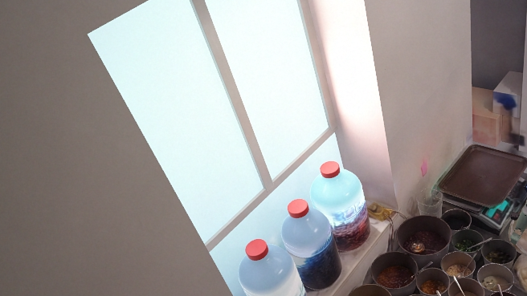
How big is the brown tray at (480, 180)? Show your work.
Physical span ≈ 30.3 cm
Opposite edges: (454, 164), (514, 185)
Span in the image = sqrt((514 - 454)^2 + (185 - 164)^2) = 64 px
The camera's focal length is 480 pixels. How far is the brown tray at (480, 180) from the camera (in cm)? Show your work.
Distance = focal length * physical span / span in the image = 480 * 30.3 / 64 = 227.2 cm
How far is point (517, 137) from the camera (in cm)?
360.6
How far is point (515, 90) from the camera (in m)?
3.41
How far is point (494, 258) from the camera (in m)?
2.02
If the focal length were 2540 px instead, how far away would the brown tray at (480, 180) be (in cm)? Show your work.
Distance = focal length * physical span / span in the image = 2540 * 30.3 / 64 = 1202.5 cm
